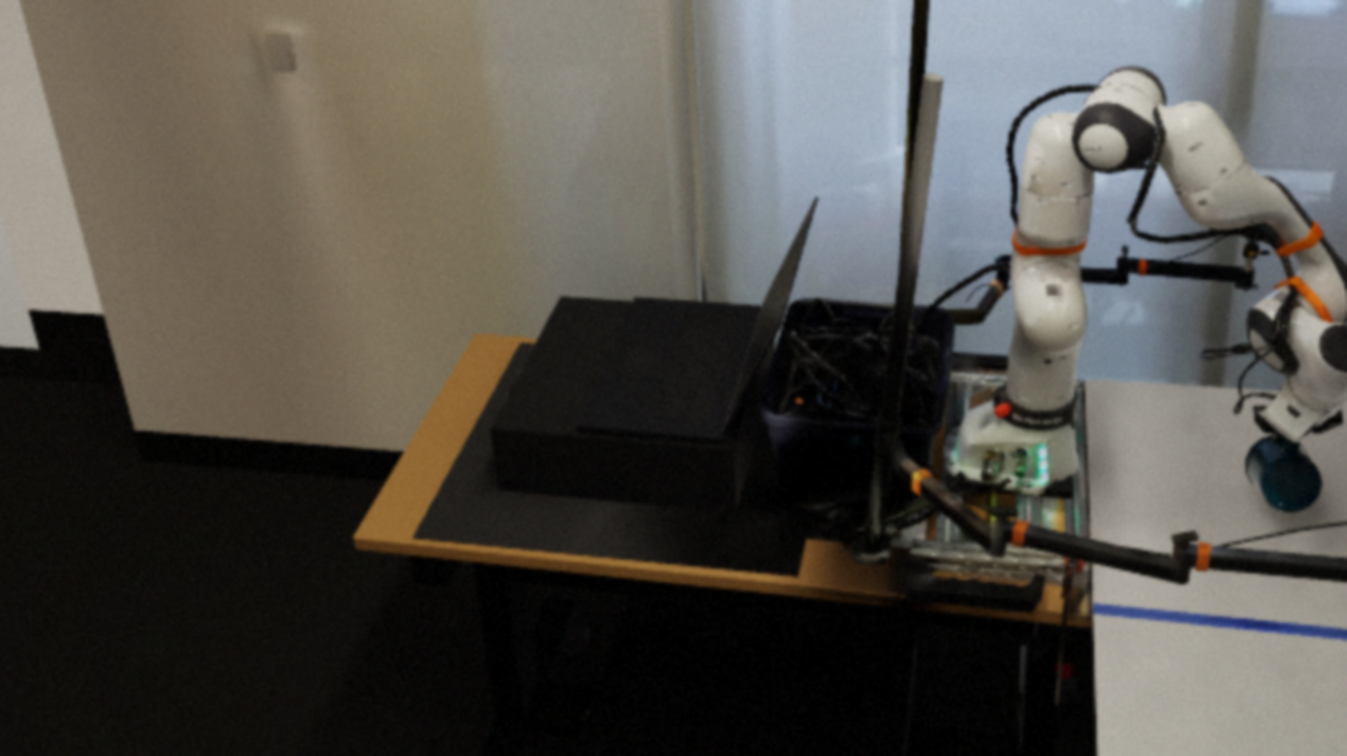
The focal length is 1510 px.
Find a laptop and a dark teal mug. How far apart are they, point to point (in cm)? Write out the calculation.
Laptop: pixel (675, 389), depth ≈ 257.6 cm
Dark teal mug: pixel (1280, 479), depth ≈ 240.5 cm
Gap across the image ≈ 97.6 cm
Depth gap = 257.6 - 240.5 = 17.1 cm
Distance = √(gap across the image² + depth gap²) = √(97.6² + 17.1²) = 99.1 cm
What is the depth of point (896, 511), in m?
2.492
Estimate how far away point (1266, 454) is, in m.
2.436
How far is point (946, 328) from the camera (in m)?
2.671
